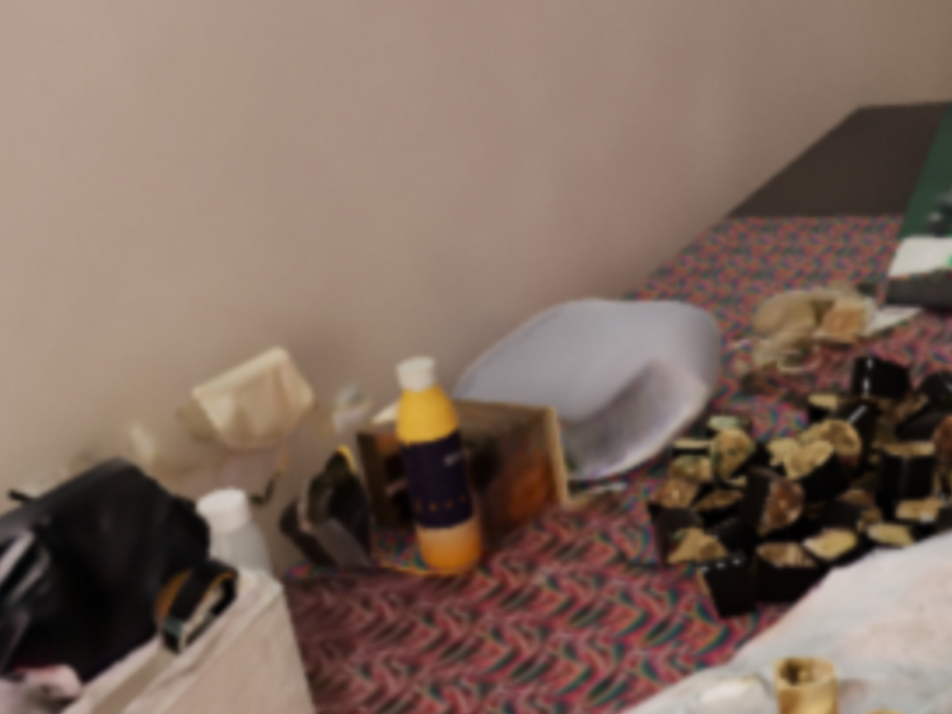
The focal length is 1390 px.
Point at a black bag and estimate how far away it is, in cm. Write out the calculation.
Position in the image: (54, 596)
Opposite edges: (3, 514), (101, 699)
Size in pixels = sqrt((101 - 3)^2 + (699 - 514)^2) = 209 px
Real size: about 16.8 cm
Distance from the camera = focal length * real size / size in pixels = 1390 * 16.8 / 209 = 111.7 cm
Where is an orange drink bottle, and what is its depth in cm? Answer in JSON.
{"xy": [418, 432], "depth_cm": 138.5}
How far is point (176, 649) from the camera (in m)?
1.165
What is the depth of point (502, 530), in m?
1.484
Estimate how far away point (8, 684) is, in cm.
104.1
